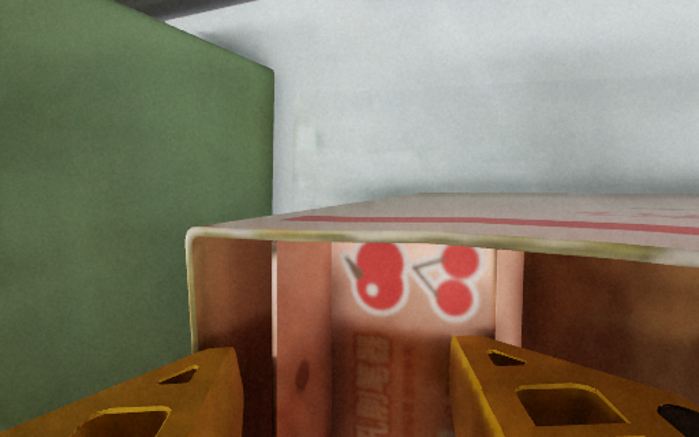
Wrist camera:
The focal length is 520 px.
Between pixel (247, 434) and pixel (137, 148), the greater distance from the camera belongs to pixel (137, 148).
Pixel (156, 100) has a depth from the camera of 14.9 cm.
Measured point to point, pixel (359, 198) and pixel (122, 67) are 8.3 cm apart.
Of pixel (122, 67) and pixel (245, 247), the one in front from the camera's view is pixel (245, 247).
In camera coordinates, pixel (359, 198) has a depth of 17.8 cm.
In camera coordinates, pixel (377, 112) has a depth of 17.1 cm.
